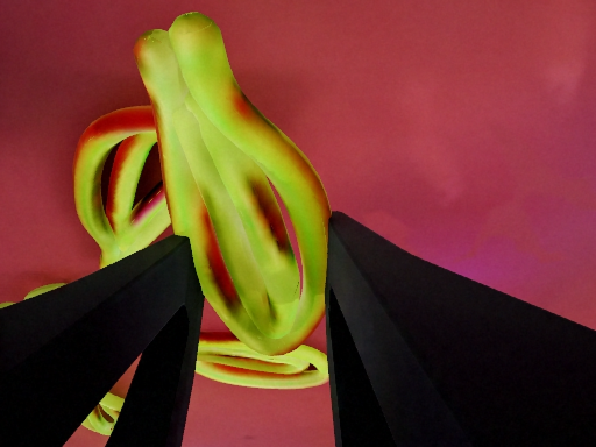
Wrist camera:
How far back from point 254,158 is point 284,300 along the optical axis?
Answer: Roughly 0.8 in.
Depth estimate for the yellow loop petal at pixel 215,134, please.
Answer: Roughly 2.5 in.
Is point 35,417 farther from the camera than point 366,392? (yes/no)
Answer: No.
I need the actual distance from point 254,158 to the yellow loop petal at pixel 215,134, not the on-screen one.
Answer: Roughly 0.3 in.
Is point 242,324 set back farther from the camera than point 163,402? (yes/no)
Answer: Yes.
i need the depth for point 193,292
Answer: Roughly 3.3 in.
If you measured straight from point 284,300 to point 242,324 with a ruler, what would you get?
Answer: Roughly 0.5 in.
